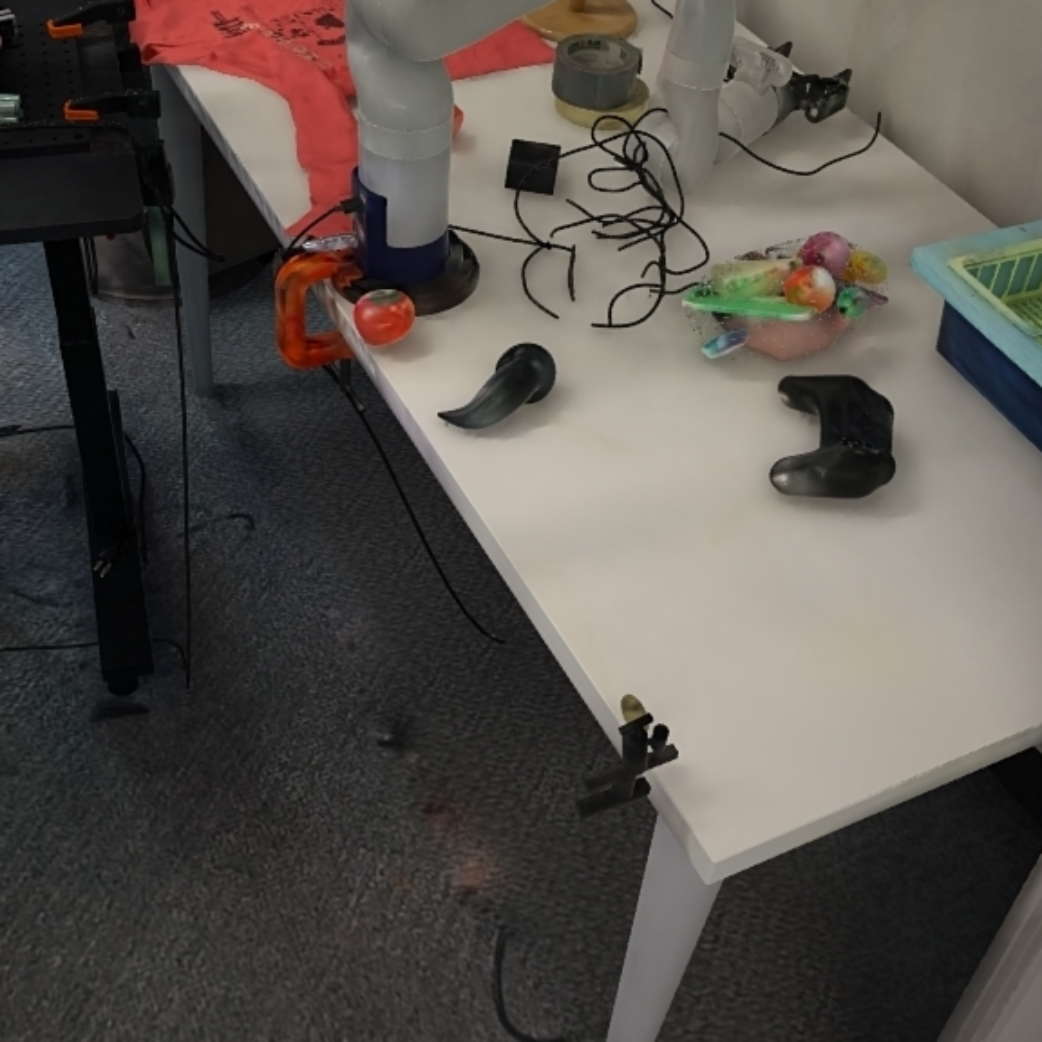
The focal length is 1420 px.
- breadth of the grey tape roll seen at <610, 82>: 0.1 metres.
